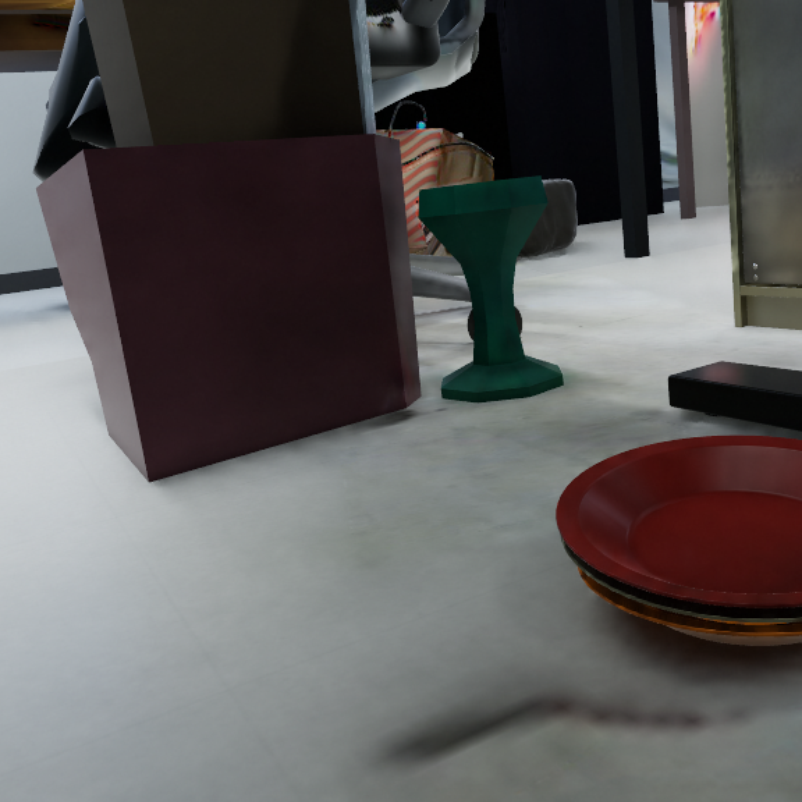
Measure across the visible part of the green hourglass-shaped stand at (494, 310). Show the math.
Real size: about 21.1 cm
Endpoints: (480, 182), (504, 399)
Size in pixels = sqrt((504 - 480)^2 + (399 - 182)^2) = 218 px
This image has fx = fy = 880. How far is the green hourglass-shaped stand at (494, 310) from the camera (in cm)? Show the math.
Depth = focal length * real size / size in pixels = 880 * 21.1 / 218 = 85.2 cm
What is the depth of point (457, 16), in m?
1.29
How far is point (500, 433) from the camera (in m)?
0.76
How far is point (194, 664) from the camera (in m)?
0.42
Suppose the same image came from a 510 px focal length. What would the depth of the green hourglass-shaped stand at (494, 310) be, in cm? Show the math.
Depth = focal length * real size / size in pixels = 510 * 21.1 / 218 = 49.4 cm
